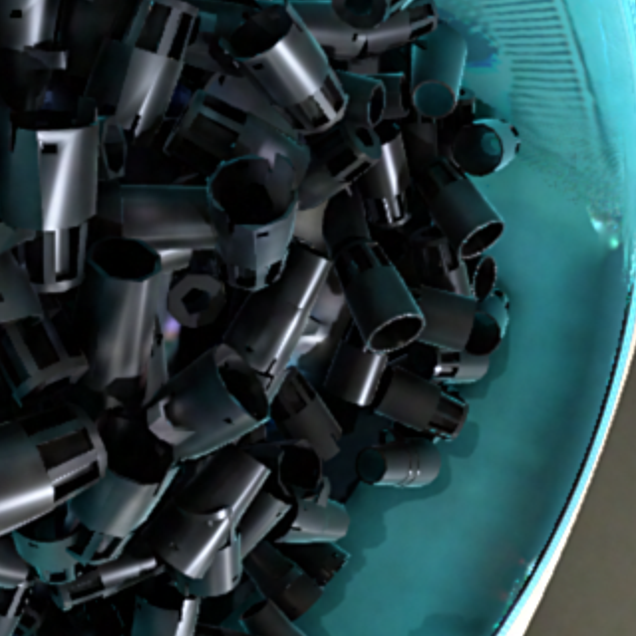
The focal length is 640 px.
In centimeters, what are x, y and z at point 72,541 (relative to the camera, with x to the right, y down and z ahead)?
(-6.6, 6.2, 15.9)

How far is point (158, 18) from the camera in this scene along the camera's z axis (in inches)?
6.13

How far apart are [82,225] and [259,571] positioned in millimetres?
215

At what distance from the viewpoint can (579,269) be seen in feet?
1.045

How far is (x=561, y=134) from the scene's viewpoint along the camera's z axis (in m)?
0.289

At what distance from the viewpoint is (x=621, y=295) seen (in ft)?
1.022

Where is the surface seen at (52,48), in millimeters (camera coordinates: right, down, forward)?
(-77, -79, 164)

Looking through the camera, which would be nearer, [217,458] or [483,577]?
[217,458]

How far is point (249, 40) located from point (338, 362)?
157 millimetres

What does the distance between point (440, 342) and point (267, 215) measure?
11.8 cm

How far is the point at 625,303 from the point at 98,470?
0.277 metres

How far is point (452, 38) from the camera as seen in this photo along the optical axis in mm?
262

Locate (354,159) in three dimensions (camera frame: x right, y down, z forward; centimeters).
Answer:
(1.4, -5.8, 22.9)

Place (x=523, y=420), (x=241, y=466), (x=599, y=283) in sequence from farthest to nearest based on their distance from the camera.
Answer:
(x=523, y=420)
(x=599, y=283)
(x=241, y=466)

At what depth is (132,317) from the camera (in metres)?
0.149

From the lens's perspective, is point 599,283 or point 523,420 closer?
point 599,283

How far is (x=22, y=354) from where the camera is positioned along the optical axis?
5.57 inches

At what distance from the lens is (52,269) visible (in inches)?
5.29

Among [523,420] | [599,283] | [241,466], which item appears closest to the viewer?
[241,466]

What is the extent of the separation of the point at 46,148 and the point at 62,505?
0.096 meters

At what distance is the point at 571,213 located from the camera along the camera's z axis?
30.9 cm

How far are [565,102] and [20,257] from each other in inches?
9.85
